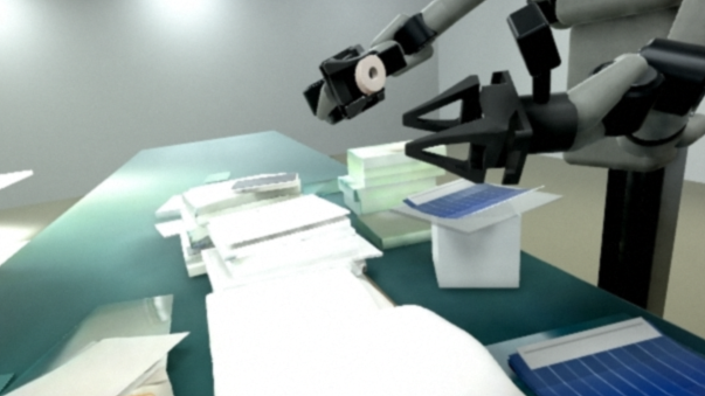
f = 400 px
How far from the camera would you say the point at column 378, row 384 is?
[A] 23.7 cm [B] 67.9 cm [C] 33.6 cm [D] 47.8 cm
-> C
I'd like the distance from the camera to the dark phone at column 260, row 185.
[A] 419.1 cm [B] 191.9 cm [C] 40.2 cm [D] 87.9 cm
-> D
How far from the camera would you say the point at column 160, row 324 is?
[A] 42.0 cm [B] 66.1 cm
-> B
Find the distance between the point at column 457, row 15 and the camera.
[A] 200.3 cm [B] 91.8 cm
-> B
